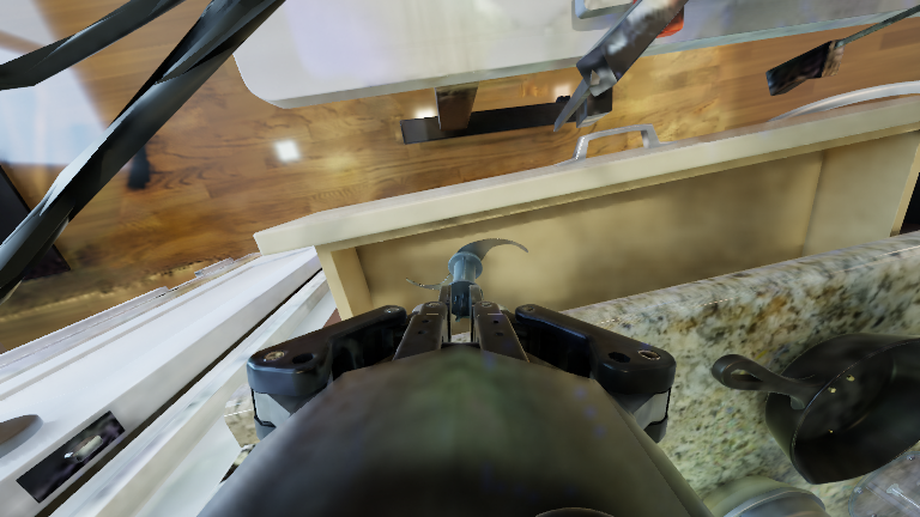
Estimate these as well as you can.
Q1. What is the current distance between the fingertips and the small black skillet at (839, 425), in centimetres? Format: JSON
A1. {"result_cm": 43.1}

